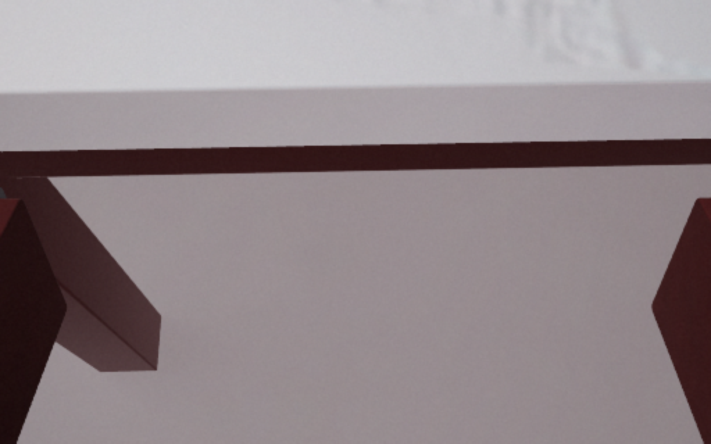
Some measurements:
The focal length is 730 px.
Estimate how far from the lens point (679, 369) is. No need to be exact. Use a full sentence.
From the lens, point (679, 369) is about 0.10 meters away.

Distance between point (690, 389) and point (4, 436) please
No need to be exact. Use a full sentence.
The straight-line distance between point (690, 389) and point (4, 436) is 0.09 meters.

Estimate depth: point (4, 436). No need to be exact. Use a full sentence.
The z-distance from the camera to point (4, 436) is 0.09 meters.

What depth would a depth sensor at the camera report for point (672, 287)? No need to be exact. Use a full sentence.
In this image, the depth of point (672, 287) is roughly 0.11 meters.

